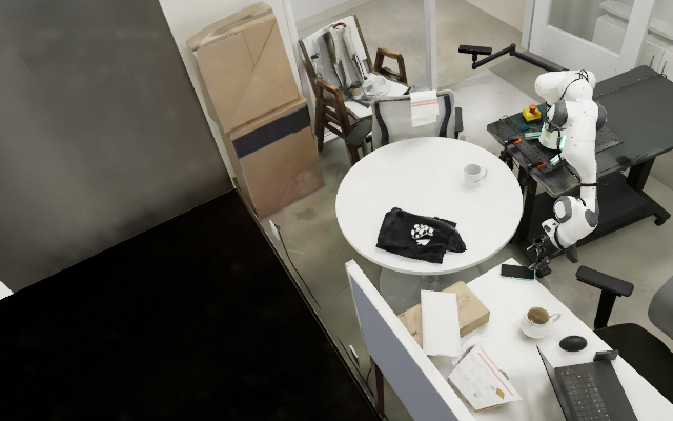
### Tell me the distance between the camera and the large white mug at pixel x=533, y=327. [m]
Seen from the camera, the large white mug at pixel x=533, y=327 lies at a depth of 2.04 m.

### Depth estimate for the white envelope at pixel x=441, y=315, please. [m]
Seen from the camera, the white envelope at pixel x=441, y=315 lies at a depth of 2.12 m.

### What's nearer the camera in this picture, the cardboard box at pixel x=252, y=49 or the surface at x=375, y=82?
Looking at the cardboard box at pixel x=252, y=49 and the surface at x=375, y=82, what sits nearer the lens is the cardboard box at pixel x=252, y=49.

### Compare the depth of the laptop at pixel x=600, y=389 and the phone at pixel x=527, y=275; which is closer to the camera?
In this photo, of the laptop at pixel x=600, y=389 and the phone at pixel x=527, y=275, the one closer to the camera is the laptop.

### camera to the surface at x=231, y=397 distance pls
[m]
Relative to the camera, the surface at x=231, y=397 sits at a depth of 2.91 m.

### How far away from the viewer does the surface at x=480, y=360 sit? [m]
The camera sees the surface at x=480, y=360 at a depth of 2.03 m.

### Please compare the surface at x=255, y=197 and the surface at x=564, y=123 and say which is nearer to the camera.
Between the surface at x=255, y=197 and the surface at x=564, y=123, the one more in the foreground is the surface at x=564, y=123.

